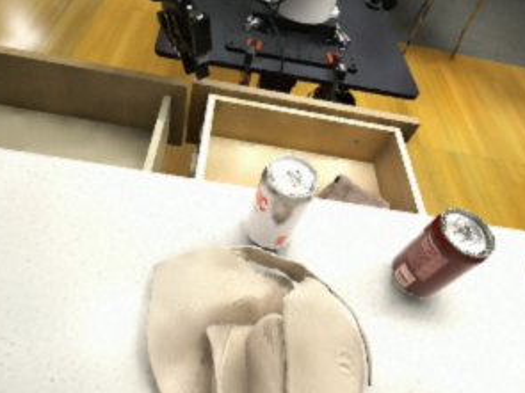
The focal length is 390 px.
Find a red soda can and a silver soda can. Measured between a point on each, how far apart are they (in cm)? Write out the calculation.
Red soda can: at (438, 258), depth ≈ 38.1 cm
Silver soda can: at (294, 178), depth ≈ 38.0 cm
Difference in the image plane ≈ 16.2 cm
Depth difference = 38.1 - 38.0 = 0.1 cm
Distance = √(difference in the image plane² + depth difference²) = √(16.2² + 0.1²) = 16.2 cm
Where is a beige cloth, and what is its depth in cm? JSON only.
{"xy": [214, 349], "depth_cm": 33.0}
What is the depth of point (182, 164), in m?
1.609
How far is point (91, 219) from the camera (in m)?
0.430
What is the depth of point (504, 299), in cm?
45.9
